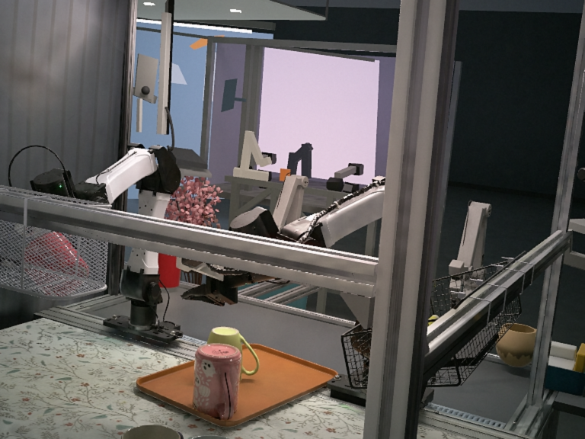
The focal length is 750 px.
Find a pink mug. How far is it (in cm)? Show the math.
Position in the image: (222, 400)
Endpoints: (193, 379), (239, 383)
Size in pixels = √((239 − 193)² + (383 − 379)²) = 46 px
Actual size ≈ 8.6 cm
Distance = focal length × actual size / size in pixels = 750 × 8.6 / 46 = 140.2 cm
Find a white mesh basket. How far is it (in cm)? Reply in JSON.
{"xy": [59, 298], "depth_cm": 89.4}
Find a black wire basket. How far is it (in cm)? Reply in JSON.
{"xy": [500, 267], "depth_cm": 111.4}
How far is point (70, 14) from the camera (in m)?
1.85
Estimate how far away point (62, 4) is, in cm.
182.4
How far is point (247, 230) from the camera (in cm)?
130.5
